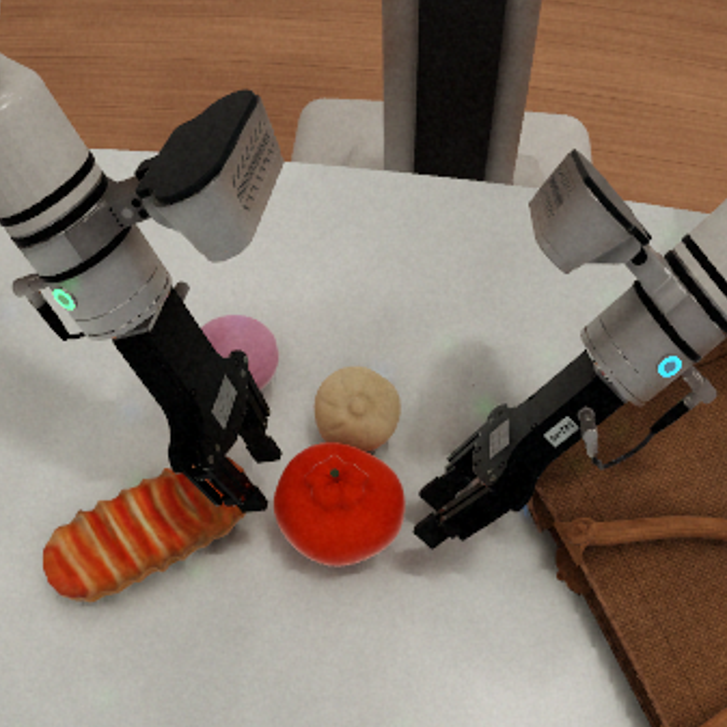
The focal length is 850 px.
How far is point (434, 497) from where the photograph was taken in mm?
547

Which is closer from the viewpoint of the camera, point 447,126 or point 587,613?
point 587,613

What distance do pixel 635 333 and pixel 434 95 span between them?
0.582 meters

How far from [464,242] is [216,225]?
37.1cm

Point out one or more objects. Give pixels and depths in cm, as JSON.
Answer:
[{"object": "orange brown ridged bread", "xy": [93, 549], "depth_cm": 53.2}]

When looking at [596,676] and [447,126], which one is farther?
[447,126]

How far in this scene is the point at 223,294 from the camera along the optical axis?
2.200 feet

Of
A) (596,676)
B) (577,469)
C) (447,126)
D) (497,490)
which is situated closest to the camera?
(497,490)

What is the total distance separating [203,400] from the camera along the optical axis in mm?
467

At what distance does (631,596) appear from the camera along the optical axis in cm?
51.4

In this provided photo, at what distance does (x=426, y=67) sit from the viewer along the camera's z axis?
2.979 ft

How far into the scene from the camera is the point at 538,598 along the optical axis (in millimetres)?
550

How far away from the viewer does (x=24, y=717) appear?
50.4cm

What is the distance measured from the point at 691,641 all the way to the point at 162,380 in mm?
363

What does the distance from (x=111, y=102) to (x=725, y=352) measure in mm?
1607

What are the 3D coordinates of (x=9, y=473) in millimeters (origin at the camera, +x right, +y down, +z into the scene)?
(-262, 83, 593)

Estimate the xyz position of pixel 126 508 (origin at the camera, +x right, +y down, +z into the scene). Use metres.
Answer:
(-0.157, 0.097, 0.548)

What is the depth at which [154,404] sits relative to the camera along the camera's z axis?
622 mm
